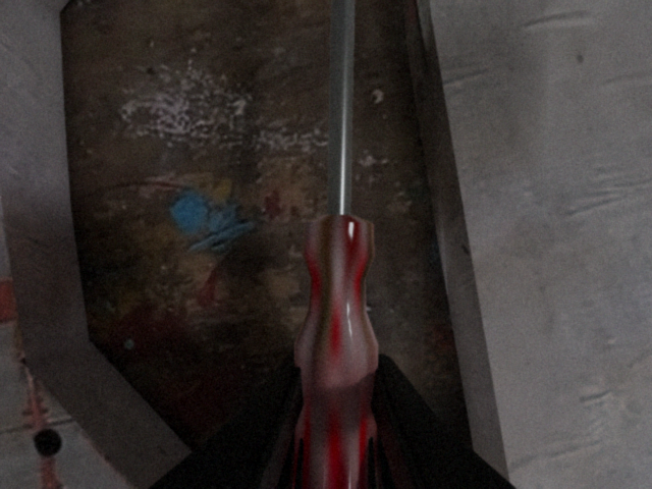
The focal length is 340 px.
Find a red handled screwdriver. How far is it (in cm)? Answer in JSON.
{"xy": [347, 425], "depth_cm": 7.7}
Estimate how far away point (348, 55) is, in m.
0.08
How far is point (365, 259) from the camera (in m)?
0.08
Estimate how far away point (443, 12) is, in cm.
10.6
